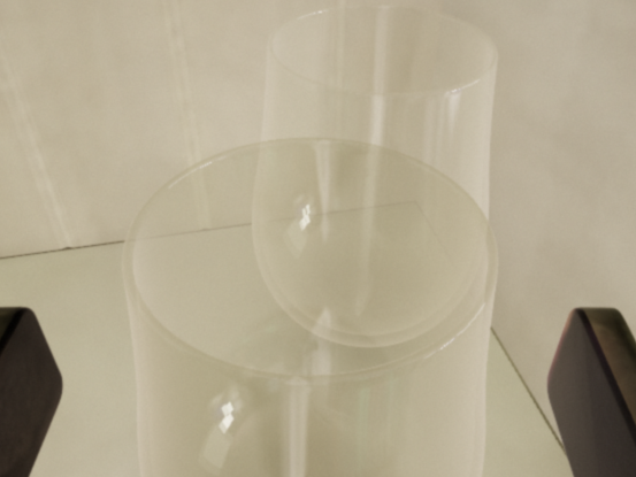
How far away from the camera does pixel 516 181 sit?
0.691ft

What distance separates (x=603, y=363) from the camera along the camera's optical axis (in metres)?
0.083

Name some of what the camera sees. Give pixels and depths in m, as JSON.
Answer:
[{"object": "clear glass", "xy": [280, 305], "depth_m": 0.186}]

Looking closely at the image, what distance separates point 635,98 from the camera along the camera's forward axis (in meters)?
0.149

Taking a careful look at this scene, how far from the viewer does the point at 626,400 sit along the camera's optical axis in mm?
78

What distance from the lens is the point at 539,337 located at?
210mm

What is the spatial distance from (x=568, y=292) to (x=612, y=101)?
0.062 m

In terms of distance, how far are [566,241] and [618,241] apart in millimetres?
24

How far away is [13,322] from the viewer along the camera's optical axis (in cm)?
9.0

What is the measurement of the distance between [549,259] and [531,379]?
51mm

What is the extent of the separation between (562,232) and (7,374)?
6.29 inches

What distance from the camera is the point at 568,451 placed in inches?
3.70

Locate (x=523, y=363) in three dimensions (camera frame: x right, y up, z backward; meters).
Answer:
(0.078, -0.048, -0.224)

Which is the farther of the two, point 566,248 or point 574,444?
point 566,248

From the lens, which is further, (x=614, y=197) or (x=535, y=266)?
(x=535, y=266)

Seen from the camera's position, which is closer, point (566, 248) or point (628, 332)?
point (628, 332)

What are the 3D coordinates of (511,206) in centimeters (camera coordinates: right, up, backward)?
(7.1, 1.2, -21.7)

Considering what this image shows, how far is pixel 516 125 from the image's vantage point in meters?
0.206
